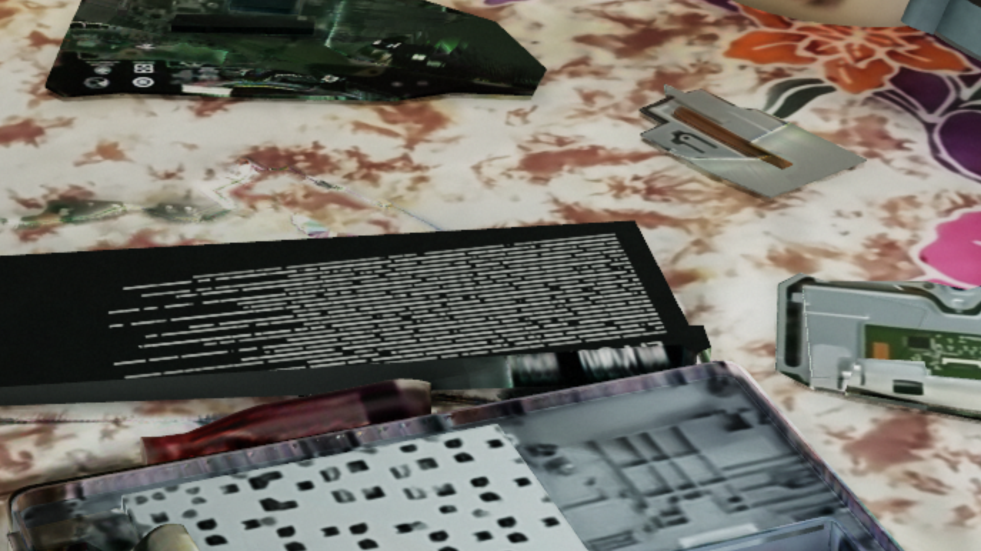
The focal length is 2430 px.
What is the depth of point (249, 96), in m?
0.91
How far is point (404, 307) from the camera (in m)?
0.77
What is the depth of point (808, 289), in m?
0.82
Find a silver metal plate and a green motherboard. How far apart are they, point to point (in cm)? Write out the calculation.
Silver metal plate: at (694, 117), depth ≈ 91.8 cm
Green motherboard: at (356, 39), depth ≈ 95.5 cm
Difference across the image ≈ 13.8 cm
Depth difference = 95.5 - 91.8 = 3.7 cm
Distance = √(difference across the image² + depth difference²) = √(13.8² + 3.7²) = 14.3 cm
